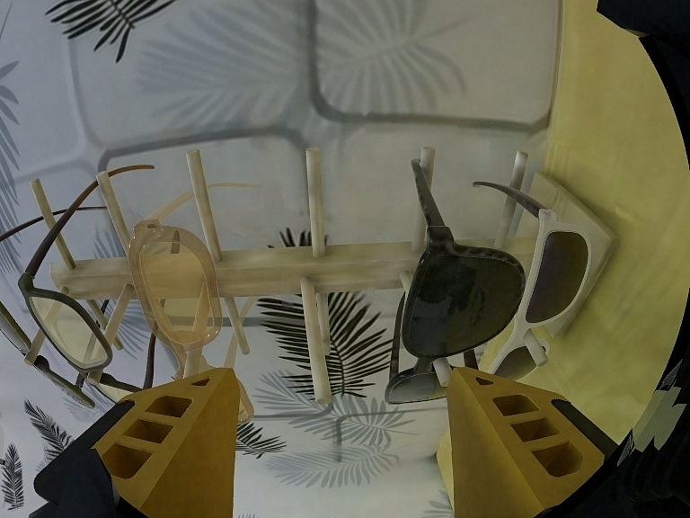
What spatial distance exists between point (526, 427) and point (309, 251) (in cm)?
16.5

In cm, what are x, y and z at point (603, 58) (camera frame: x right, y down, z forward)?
(16.9, -13.2, 14.0)

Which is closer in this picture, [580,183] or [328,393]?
[328,393]

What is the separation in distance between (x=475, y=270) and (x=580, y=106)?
6.65 inches

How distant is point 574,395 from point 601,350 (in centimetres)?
5.1

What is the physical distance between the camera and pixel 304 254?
205mm

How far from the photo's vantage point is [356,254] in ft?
0.68

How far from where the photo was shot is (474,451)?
2.80 inches

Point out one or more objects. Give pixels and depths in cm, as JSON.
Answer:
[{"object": "translucent orange glasses", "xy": [171, 288], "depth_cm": 13.2}, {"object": "dark frame clear eyeglasses", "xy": [63, 330], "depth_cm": 11.1}, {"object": "wooden display rack", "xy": [327, 267], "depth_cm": 20.0}, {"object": "black sunglasses", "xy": [465, 290], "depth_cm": 12.8}]

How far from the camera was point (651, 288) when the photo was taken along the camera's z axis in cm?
13.6

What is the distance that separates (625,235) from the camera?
155 millimetres

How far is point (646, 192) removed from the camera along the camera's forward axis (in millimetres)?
134

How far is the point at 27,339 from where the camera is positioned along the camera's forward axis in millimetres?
118

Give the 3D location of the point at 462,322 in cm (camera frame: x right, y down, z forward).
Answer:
(5.2, 2.8, 13.7)

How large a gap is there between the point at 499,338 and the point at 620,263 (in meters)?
0.19

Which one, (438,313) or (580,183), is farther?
(580,183)

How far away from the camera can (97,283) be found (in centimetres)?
19.0
